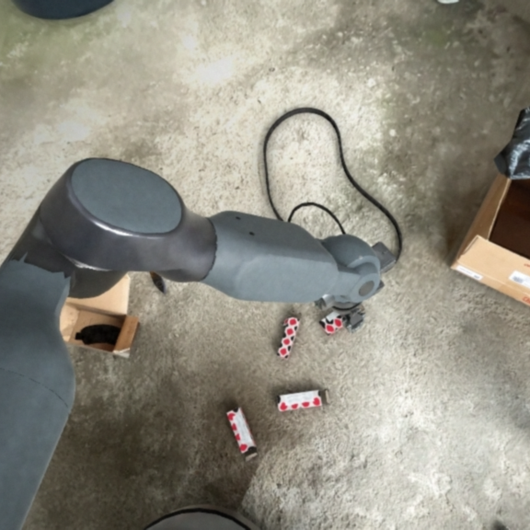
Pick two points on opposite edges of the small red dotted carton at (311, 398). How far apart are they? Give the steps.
True span ≈ 10.3 cm
Edges: (278, 403), (329, 396)
Span in the image = sqrt((329 - 278)^2 + (403 - 396)^2) = 51 px
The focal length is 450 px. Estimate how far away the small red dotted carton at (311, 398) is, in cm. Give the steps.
Distance from the camera = focal length * true span / span in the image = 450 * 10.3 / 51 = 90.9 cm
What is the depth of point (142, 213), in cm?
37.3
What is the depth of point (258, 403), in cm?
92.2
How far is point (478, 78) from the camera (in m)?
1.146
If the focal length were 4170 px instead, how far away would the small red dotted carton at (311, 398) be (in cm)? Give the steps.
Distance from the camera = focal length * true span / span in the image = 4170 * 10.3 / 51 = 842.2 cm
